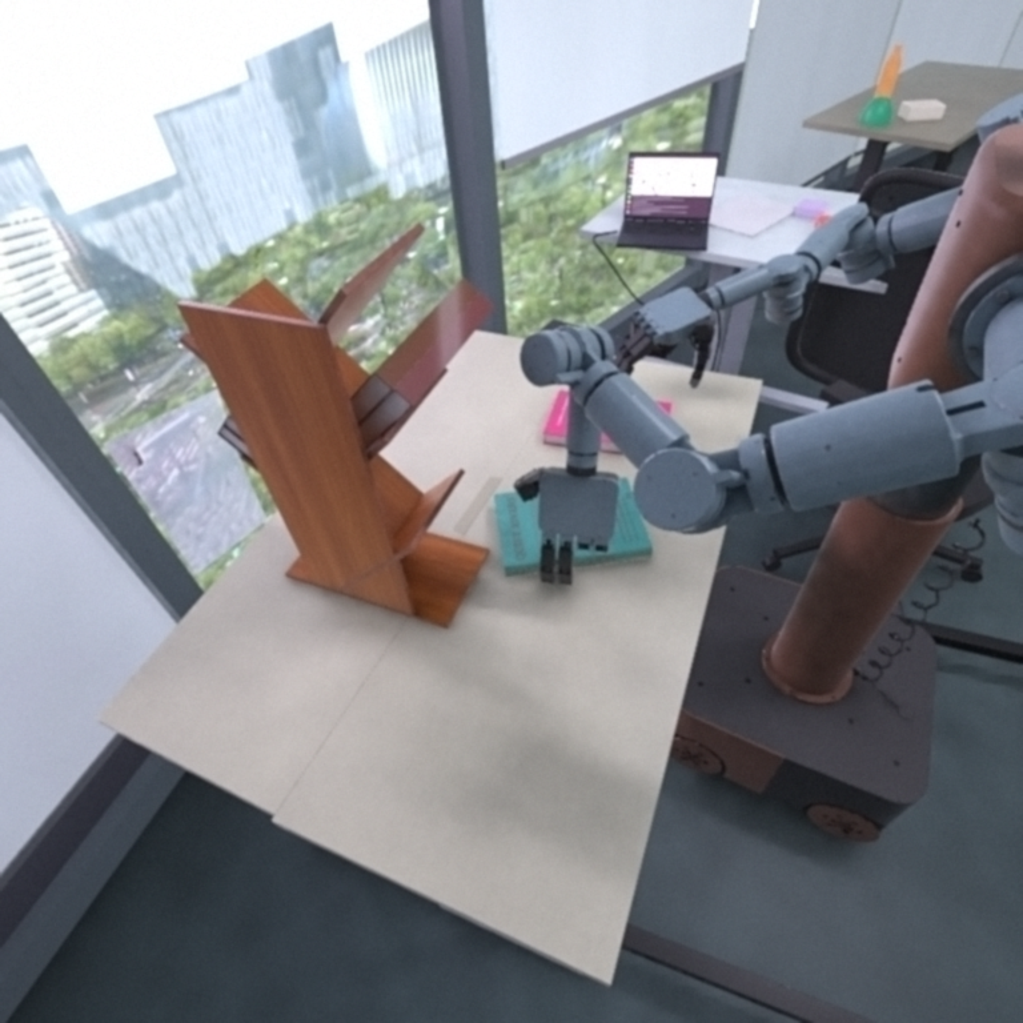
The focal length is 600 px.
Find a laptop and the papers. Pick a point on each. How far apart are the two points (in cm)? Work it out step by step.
Laptop: pixel (682, 175), depth ≈ 185.3 cm
Papers: pixel (753, 211), depth ≈ 195.8 cm
Offset across the image ≈ 26.5 cm
Depth offset = 195.8 - 185.3 = 10.5 cm
Total distance = sqrt(offset across the image^2 + depth offset^2) = sqrt(26.5^2 + 10.5^2) = 28.5 cm
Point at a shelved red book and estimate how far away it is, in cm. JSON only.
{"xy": [465, 320], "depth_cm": 75.2}
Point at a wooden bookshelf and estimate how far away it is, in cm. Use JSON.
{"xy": [303, 412], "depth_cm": 68.5}
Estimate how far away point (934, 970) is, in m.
1.237
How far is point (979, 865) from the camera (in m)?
1.359
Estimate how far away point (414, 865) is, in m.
0.707
